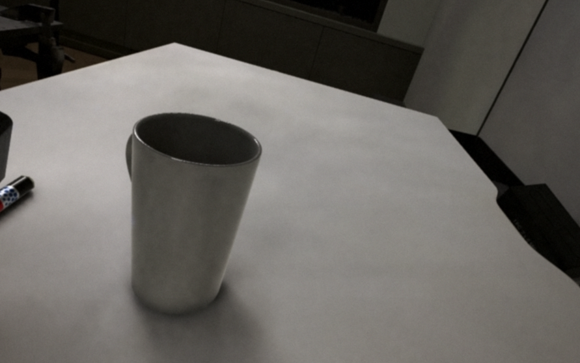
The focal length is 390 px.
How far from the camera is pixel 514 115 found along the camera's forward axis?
132.1 centimetres

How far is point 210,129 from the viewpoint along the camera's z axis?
0.294 metres

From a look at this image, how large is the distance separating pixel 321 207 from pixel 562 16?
1.220 metres

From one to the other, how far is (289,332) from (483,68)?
5.773 feet

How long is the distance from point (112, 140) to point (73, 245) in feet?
0.694

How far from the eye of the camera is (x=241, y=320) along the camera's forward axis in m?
0.294

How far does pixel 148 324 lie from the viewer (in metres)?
0.270

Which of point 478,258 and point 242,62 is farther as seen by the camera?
point 242,62

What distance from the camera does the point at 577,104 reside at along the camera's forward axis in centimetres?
102.0

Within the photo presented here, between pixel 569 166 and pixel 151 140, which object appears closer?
pixel 151 140

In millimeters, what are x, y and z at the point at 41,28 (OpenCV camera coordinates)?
(-474, -292, 723)

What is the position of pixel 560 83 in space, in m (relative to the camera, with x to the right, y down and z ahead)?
(0.776, -0.281, 1.121)

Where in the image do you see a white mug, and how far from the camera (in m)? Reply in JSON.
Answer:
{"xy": [170, 240], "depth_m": 0.247}

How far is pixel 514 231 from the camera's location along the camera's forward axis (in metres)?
0.567

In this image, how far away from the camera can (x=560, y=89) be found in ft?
3.652

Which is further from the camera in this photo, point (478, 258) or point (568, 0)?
point (568, 0)

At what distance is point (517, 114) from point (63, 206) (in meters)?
1.381

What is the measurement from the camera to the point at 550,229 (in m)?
0.807
